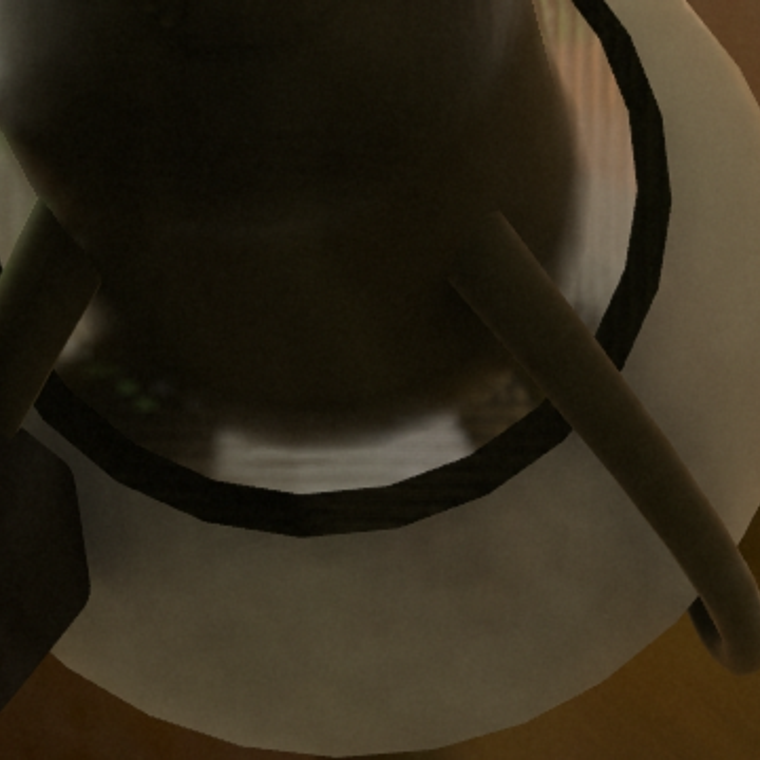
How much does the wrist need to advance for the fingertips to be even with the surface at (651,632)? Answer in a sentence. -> It's 0.8 inches.
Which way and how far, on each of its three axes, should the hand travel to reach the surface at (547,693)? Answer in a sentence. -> That's 0.0 inches to the right, 1.1 inches down and 0.7 inches forward.
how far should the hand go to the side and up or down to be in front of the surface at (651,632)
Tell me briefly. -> About 0.5 inches to the right and 0.9 inches down.
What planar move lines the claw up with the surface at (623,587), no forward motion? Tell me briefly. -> Approximately 0.3 inches to the right and 0.4 inches down.
